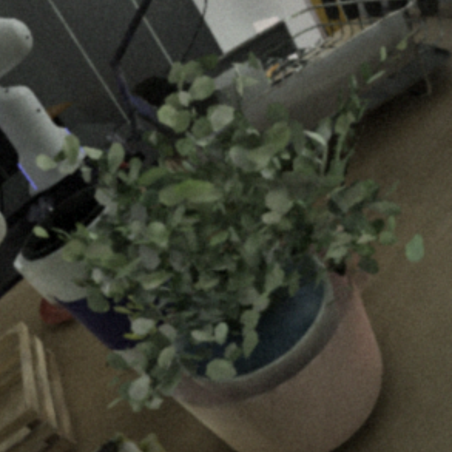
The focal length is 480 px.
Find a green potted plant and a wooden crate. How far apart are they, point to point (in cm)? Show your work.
Green potted plant: pixel (284, 312), depth ≈ 25.8 cm
Wooden crate: pixel (37, 438), depth ≈ 35.5 cm
Offset across the image ≈ 23.4 cm
Depth offset = 35.5 − 25.8 = 9.7 cm
Distance = √(offset across the image² + depth offset²) = √(23.4² + 9.7²) = 25.3 cm
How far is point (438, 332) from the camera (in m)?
0.29
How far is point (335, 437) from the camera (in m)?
0.24
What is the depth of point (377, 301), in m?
0.34
